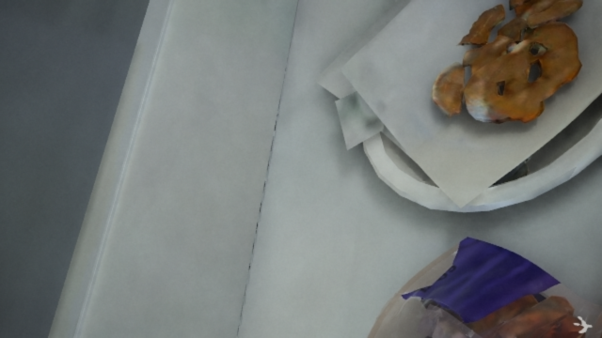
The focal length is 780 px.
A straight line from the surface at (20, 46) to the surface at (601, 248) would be 274 millimeters long.
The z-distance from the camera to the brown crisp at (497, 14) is 403 millimeters.
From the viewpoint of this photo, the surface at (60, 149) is 370 millimeters away.
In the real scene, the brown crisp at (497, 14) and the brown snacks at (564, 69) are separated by 55 millimeters, point to point.
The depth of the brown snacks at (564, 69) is 366 millimeters.
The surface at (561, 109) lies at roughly 362 millimeters from the camera.
